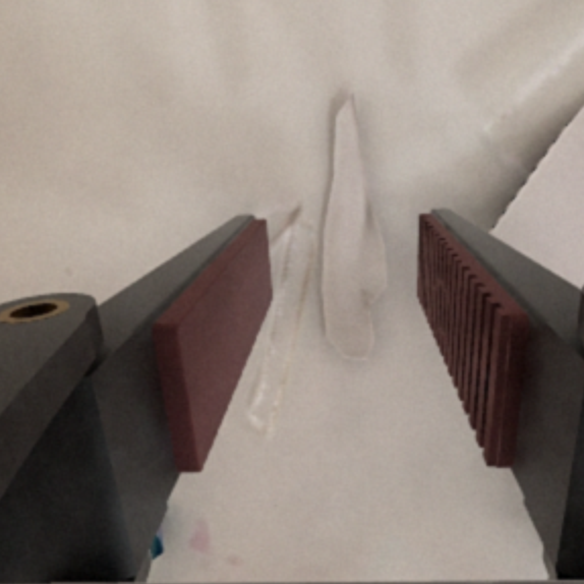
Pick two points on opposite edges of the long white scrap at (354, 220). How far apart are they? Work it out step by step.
True span ≈ 7.9 cm
Endpoints: (354, 105), (354, 360)
Span in the image = 360 − 105 = 255 px
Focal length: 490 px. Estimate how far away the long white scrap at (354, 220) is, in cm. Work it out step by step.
Distance from the camera = focal length × true span / span in the image = 490 × 7.9 / 255 = 15.2 cm
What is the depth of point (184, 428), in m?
0.062
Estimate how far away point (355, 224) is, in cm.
15.0
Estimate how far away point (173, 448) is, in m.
0.063
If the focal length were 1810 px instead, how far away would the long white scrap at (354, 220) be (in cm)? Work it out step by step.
Distance from the camera = focal length × true span / span in the image = 1810 × 7.9 / 255 = 56.1 cm
